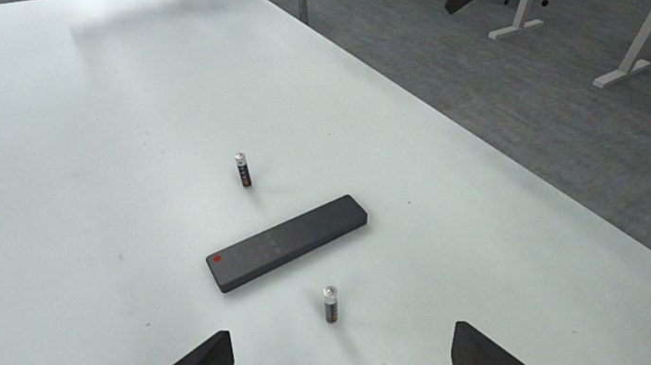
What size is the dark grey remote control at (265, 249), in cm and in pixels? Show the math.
Real size ≈ 15.0 cm
Edges: (213, 276), (358, 204)
Apparent size = sqrt((358 - 213)^2 + (276 - 204)^2) = 162 px
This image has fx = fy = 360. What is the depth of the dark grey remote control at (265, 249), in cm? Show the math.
Depth = focal length * real size / apparent size = 360 * 15.0 / 162 = 33.3 cm
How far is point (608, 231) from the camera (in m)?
0.374
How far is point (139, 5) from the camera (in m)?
0.777
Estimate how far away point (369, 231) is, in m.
0.363
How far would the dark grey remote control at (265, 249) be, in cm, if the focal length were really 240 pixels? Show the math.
Depth = focal length * real size / apparent size = 240 * 15.0 / 162 = 22.2 cm
